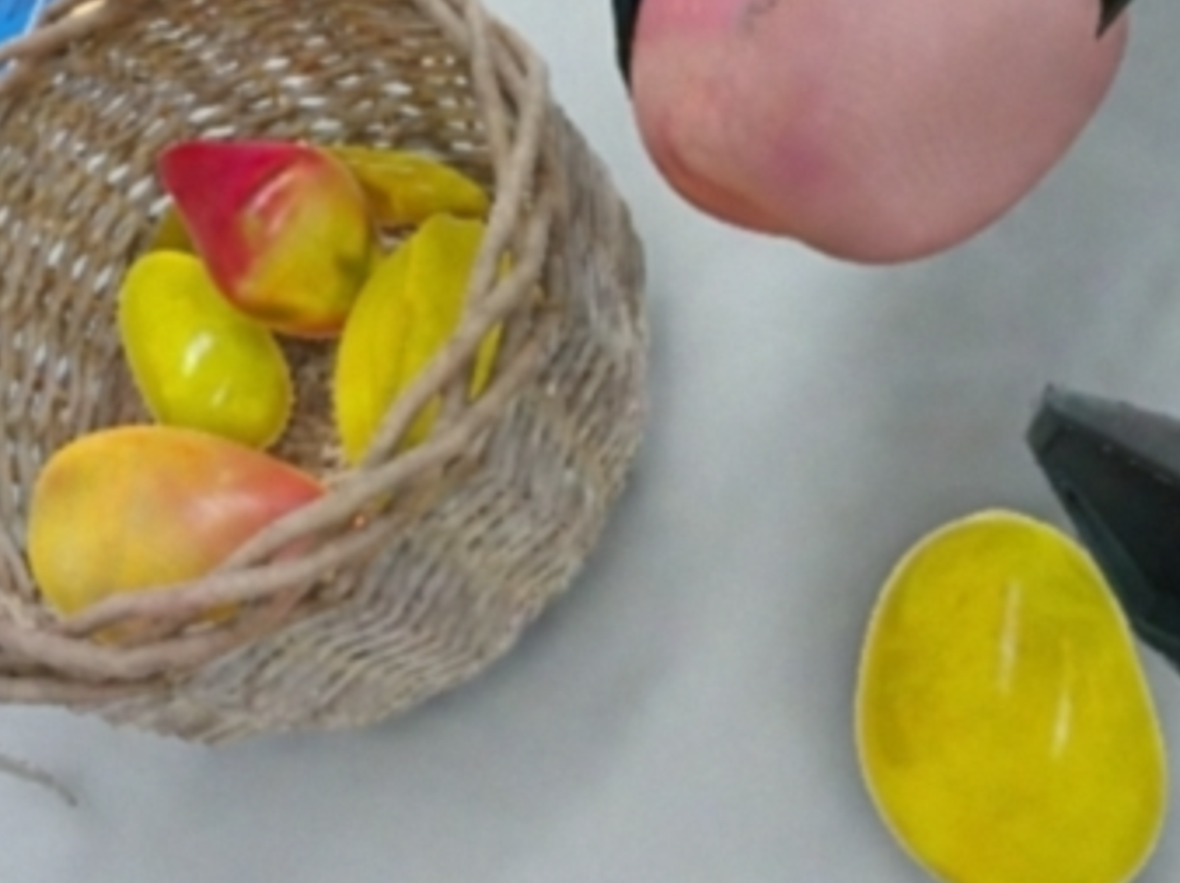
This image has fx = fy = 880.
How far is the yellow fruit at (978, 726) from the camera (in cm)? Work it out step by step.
Physical span ~ 5.3 cm
Opposite edges: (862, 766), (1140, 673)
Apparent span = sqrt((1140 - 862)**2 + (766 - 673)**2) = 293 px
Distance = focal length * physical span / apparent span = 880 * 5.3 / 293 = 15.9 cm
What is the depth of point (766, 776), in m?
0.209
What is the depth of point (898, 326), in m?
0.245
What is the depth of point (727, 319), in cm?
26.2
